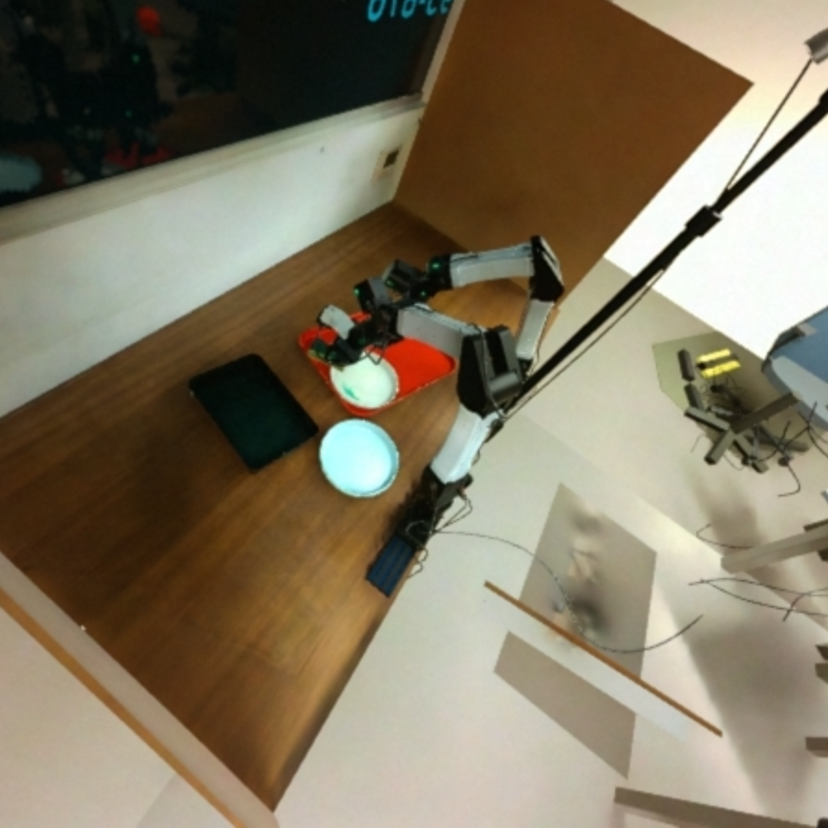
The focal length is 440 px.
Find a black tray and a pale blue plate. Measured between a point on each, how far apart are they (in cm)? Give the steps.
Black tray: pixel (225, 397), depth ≈ 100.4 cm
Pale blue plate: pixel (362, 469), depth ≈ 100.6 cm
Gap in the image plane ≈ 35.5 cm
Depth gap = 100.6 - 100.4 = 0.2 cm
Total distance = √(gap in the image plane² + depth gap²) = √(35.5² + 0.2²) = 35.5 cm
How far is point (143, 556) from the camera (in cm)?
77.8
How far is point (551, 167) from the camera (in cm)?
140.8
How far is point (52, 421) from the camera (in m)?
0.863
